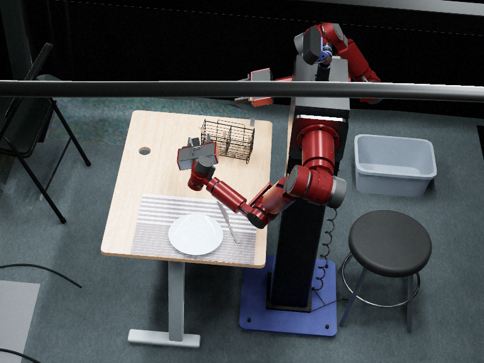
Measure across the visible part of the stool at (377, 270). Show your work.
Actual span ≈ 33.7 cm
Edge pixels: (343, 262), (420, 281)
Span in pixels = √((420 - 343)² + (281 - 262)²) = 79 px
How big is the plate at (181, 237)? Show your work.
Actual span ≈ 20.0 cm
Edge pixels: (168, 234), (222, 234)
Span in pixels = 222 - 168 = 54 px
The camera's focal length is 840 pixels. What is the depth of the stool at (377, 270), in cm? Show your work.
Distance = focal length · actual span / span in pixels = 840 · 33.7 / 79 = 358.3 cm
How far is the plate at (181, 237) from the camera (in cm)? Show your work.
Distance = focal length · actual span / span in pixels = 840 · 20.0 / 54 = 311.1 cm
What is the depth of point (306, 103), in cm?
279.3
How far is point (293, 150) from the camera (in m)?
2.872
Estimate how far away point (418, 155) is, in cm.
432.9
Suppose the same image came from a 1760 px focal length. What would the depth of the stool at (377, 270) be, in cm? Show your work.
Distance = focal length · actual span / span in pixels = 1760 · 33.7 / 79 = 750.8 cm
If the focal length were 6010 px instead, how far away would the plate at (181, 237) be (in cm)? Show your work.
Distance = focal length · actual span / span in pixels = 6010 · 20.0 / 54 = 2225.9 cm
